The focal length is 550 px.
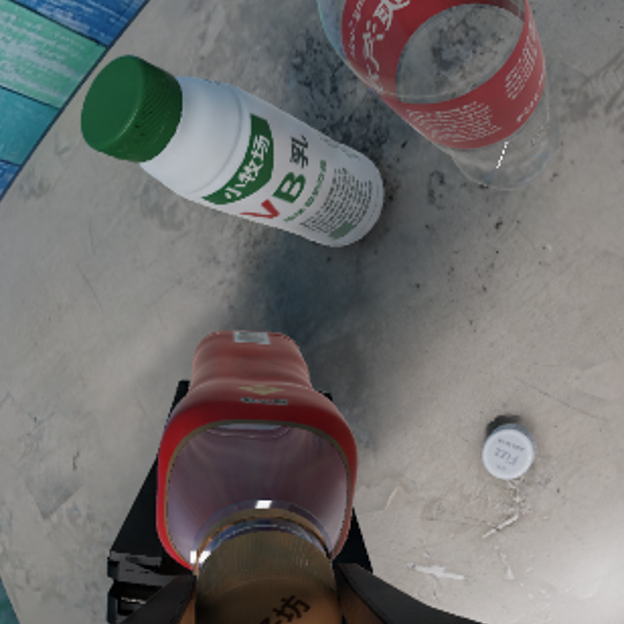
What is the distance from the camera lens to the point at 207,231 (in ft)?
1.38

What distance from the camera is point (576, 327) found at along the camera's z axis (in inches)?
11.42

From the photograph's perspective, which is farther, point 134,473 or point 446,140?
point 134,473

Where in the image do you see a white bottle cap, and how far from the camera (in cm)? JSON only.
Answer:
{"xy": [513, 460], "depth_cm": 29.2}

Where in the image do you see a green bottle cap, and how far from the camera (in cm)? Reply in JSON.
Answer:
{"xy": [118, 122], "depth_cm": 18.2}

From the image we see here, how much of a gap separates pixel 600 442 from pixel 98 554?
1.438 ft

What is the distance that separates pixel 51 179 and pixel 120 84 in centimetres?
40.7

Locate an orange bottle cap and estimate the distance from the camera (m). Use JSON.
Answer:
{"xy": [258, 614], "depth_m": 0.098}

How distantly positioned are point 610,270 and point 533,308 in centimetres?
5.0

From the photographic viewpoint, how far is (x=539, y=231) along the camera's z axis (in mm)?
301

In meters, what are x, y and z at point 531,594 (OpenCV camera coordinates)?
(0.135, 0.175, 0.293)

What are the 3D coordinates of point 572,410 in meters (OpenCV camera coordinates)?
(0.147, 0.059, 0.290)

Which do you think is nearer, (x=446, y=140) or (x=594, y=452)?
(x=446, y=140)

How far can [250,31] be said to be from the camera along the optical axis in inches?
15.95

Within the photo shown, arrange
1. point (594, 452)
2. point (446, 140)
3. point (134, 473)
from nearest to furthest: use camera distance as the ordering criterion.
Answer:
1. point (446, 140)
2. point (594, 452)
3. point (134, 473)

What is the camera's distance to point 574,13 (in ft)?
0.93

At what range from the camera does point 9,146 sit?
0.55 m

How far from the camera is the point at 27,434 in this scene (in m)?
0.54

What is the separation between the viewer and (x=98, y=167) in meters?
0.49

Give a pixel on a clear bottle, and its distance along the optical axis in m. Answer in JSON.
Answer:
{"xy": [464, 57], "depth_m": 0.146}

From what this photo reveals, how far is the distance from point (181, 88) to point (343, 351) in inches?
8.28
